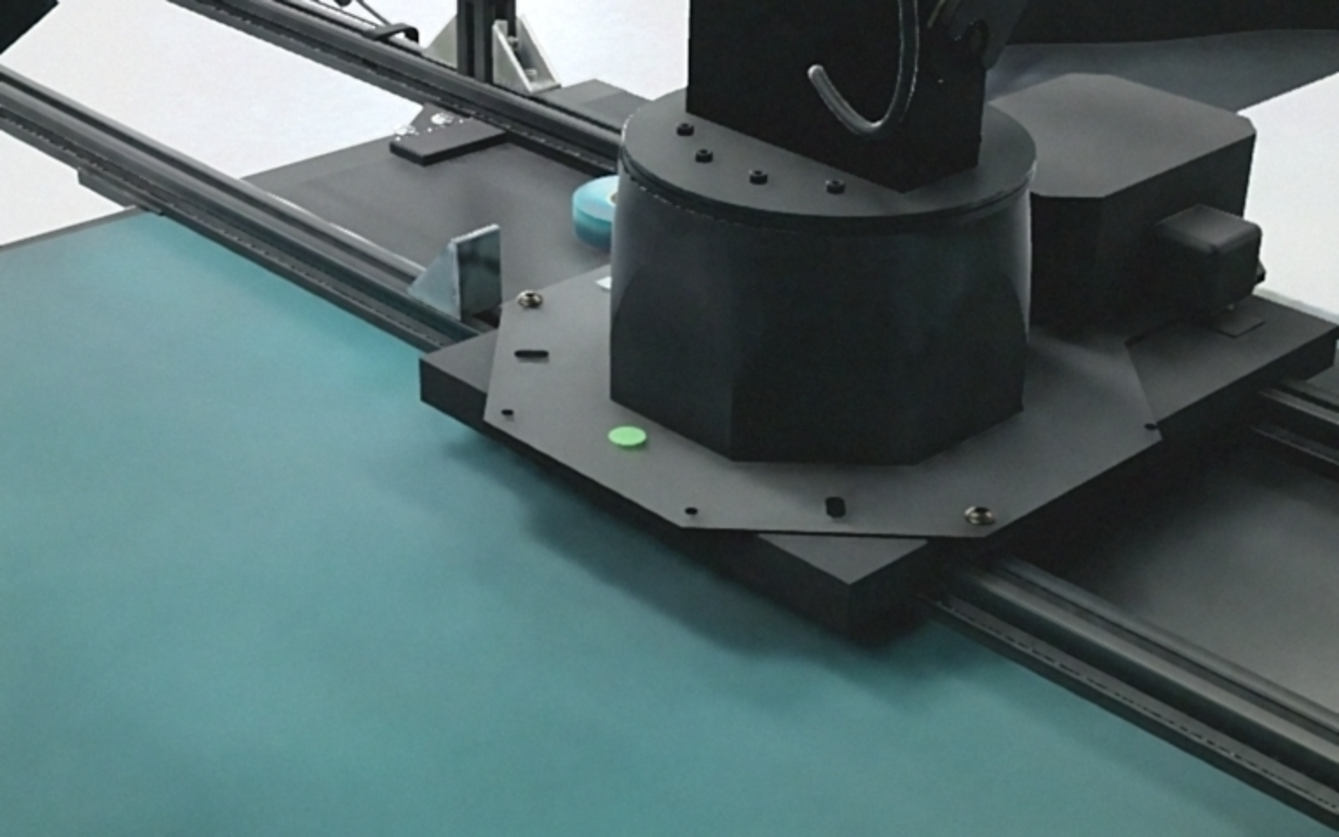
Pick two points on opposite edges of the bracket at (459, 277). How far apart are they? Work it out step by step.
Real size ~ 2.7 cm
Opposite edges: (448, 244), (473, 315)
Apparent size = sqrt((473 - 448)**2 + (315 - 244)**2) = 75 px
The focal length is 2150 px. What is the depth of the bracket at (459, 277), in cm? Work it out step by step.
Distance from the camera = focal length * real size / apparent size = 2150 * 2.7 / 75 = 77.4 cm
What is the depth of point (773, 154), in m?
0.63
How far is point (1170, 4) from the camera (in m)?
2.06
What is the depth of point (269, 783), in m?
0.53
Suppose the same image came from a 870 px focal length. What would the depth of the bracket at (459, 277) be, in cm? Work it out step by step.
Distance from the camera = focal length * real size / apparent size = 870 * 2.7 / 75 = 31.3 cm
